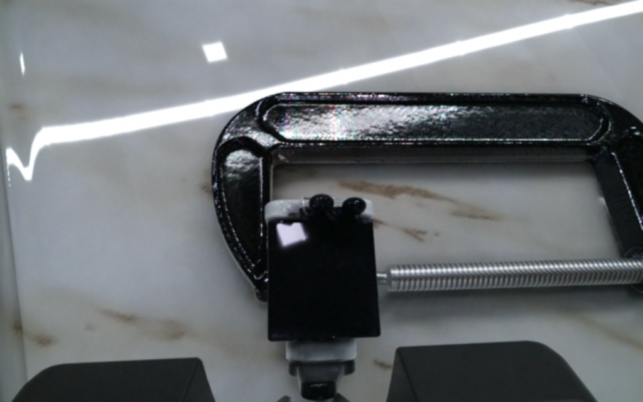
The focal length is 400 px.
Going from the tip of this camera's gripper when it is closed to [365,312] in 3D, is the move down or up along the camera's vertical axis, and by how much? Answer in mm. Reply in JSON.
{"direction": "up", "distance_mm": 33}

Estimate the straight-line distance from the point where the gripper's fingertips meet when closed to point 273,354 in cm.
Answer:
7.9

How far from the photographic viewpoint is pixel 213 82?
28.3 cm

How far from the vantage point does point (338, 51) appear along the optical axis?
29.9 cm

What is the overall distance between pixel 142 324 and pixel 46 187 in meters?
0.108

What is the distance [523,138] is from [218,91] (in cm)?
21.0

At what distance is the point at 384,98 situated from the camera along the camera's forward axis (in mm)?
267

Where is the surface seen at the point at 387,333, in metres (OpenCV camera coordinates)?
(0.038, 0.077, 0.231)

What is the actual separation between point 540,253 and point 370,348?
125mm

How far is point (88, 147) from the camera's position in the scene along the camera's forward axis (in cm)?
26.0

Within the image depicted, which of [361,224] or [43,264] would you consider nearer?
[361,224]

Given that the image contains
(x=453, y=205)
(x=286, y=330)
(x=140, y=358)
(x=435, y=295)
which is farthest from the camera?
(x=453, y=205)

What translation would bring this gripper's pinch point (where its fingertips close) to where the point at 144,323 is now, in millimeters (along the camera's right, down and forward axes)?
(-96, -7, 77)

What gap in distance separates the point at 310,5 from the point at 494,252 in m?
0.229

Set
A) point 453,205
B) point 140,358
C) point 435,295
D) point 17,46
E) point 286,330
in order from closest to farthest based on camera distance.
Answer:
point 286,330 → point 140,358 → point 435,295 → point 453,205 → point 17,46

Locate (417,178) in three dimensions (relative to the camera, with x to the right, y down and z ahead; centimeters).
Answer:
(6.4, -1.5, 26.6)

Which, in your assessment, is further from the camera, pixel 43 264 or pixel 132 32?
pixel 132 32

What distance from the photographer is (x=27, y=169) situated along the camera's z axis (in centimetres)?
25.3

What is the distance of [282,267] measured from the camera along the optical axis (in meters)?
0.157

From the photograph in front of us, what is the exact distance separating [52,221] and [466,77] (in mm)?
297

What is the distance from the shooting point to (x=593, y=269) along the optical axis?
0.227m

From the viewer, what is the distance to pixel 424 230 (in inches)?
9.99

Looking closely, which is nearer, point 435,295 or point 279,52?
point 435,295

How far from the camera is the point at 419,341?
0.755ft

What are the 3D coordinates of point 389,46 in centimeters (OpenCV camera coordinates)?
(5.1, -11.8, 30.4)

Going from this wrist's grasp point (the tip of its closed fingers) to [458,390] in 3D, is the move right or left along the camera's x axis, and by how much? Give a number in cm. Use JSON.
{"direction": "right", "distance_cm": 1.8}

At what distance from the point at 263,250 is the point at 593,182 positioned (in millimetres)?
229
